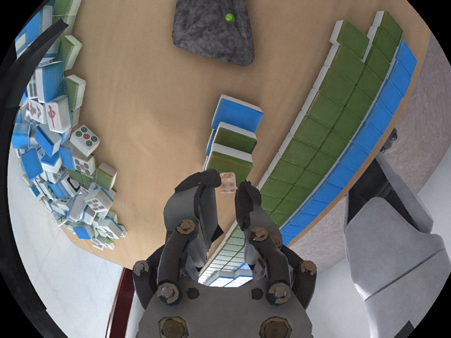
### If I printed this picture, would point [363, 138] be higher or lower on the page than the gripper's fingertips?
Point [363, 138] is higher in the picture.

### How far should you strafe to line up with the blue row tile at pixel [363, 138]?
Should be 166 millimeters right.

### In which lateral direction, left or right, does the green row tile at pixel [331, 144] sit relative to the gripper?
That's right.

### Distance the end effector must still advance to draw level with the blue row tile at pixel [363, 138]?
Around 56 millimeters to go.

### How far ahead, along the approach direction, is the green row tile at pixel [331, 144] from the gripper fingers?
Roughly 59 millimeters.

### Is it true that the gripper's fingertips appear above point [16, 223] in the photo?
Yes.

